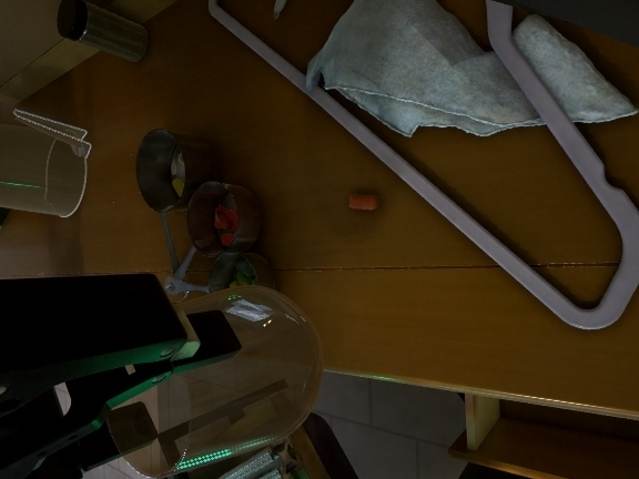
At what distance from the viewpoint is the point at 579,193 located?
10.11 inches

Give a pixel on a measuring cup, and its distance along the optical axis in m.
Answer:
(246, 233), 0.380 m

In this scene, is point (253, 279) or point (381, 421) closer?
point (253, 279)

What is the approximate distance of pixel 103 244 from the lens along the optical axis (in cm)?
55.4

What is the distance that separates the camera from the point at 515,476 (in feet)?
2.75

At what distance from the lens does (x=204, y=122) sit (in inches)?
17.26

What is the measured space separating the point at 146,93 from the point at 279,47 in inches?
8.11

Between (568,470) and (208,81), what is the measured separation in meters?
0.63

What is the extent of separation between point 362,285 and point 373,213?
2.26 inches

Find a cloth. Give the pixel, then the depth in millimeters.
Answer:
(432, 89), 276 millimeters

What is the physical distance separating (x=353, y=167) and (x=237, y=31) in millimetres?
187

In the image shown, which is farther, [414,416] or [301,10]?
[414,416]

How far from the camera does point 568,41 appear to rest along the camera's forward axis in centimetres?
24.9

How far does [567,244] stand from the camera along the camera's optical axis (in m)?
0.26

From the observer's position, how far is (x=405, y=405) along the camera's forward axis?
4.088 feet

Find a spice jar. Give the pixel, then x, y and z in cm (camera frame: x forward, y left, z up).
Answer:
[110,38], at (45.8, 23.5, 22.6)

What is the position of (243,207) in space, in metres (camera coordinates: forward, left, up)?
(0.374, 0.069, 0.028)

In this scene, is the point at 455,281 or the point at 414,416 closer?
the point at 455,281

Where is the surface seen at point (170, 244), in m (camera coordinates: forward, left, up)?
(0.426, 0.155, -0.005)

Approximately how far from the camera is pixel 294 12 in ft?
1.22
